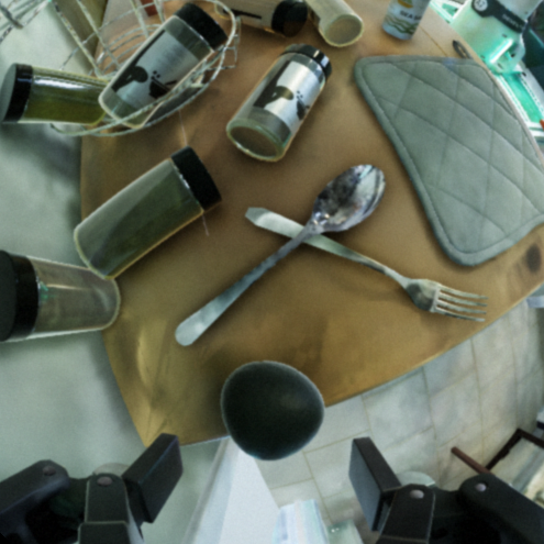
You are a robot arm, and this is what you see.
**Please report the distance between the lens and the fork at [421, 295]. Use a full sentence.**
From the lens, the fork at [421, 295] is about 16.5 cm away.

**Estimate how far from the lens the grey quilted mat at [484, 202] is. Use a full sentence.**
Looking through the camera, the grey quilted mat at [484, 202] is about 16.8 cm away.

**What's the extra depth of the wire basket at [192, 84] beyond the surface at [8, 289]? Use a full sentence.**
Relative to the surface at [8, 289], the wire basket at [192, 84] is further back by 9.4 cm.

**Is the surface at [498, 134] set back farther from the camera than the surface at [293, 106]? True or false?**
True

**Is it the case that the surface at [328, 137] is closer to the camera than the surface at [292, 379]? True or false?**
False

**Let me know whether the surface at [191, 278] is farther from the camera than 7 cm. True or false?**
True

**How far into the scene is the surface at [461, 285], counting from the camera? Use a full sentence.**
Seen from the camera, the surface at [461, 285] lies at a depth of 16.8 cm.

**Checking: how far is the grey quilted mat at [484, 202] from the wire basket at [192, 84]? Use a full sentence.**
The 3D distance between the grey quilted mat at [484, 202] and the wire basket at [192, 84] comes to 25.9 cm.

